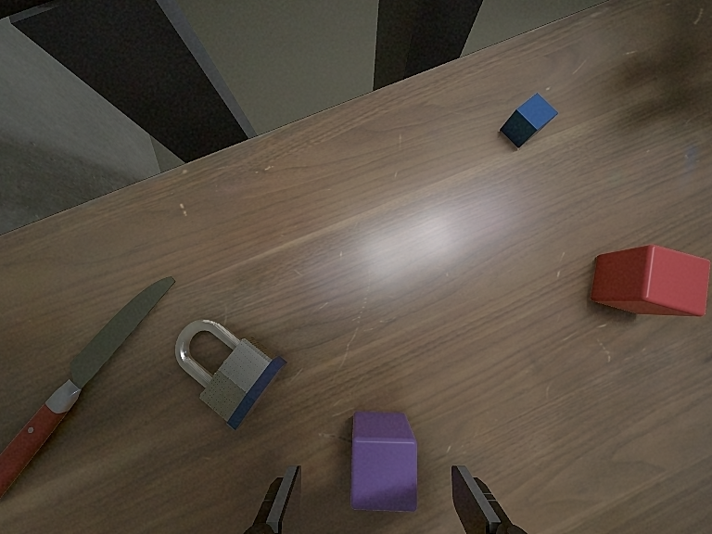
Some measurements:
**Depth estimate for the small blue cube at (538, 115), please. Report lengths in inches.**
8.1

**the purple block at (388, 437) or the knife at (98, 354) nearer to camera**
purple block

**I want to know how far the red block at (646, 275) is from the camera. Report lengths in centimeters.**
17.0

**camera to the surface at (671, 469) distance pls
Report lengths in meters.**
0.189

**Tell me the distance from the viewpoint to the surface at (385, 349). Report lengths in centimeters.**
20.4

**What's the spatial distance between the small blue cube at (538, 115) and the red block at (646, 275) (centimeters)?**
14.5

